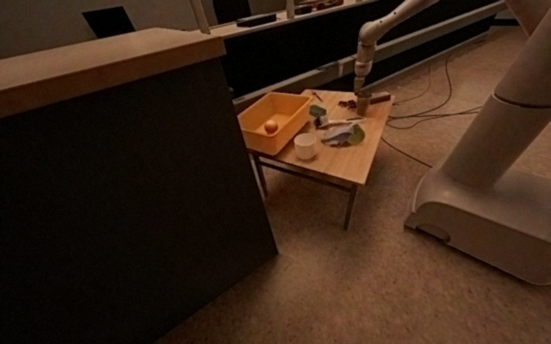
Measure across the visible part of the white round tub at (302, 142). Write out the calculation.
Physical size ≈ 12.0 cm
Edges: (305, 133), (305, 159)
Size in pixels = 159 - 133 = 26 px
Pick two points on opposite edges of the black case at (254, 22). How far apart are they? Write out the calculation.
Physical size ≈ 27.3 cm
Edges: (238, 26), (276, 17)
Size in pixels = √((276 - 238)² + (26 - 17)²) = 39 px
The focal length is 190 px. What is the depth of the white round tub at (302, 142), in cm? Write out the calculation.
Distance from the camera = focal length × physical size / size in pixels = 190 × 12.0 / 26 = 87.7 cm
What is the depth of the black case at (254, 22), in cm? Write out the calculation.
Distance from the camera = focal length × physical size / size in pixels = 190 × 27.3 / 39 = 133.0 cm
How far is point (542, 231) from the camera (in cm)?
64.1
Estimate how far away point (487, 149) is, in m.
0.652
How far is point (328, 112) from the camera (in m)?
1.107
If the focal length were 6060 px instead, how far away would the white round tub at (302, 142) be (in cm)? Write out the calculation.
Distance from the camera = focal length × physical size / size in pixels = 6060 × 12.0 / 26 = 2796.9 cm
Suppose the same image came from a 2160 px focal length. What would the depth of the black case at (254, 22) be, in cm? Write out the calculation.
Distance from the camera = focal length × physical size / size in pixels = 2160 × 27.3 / 39 = 1512.0 cm
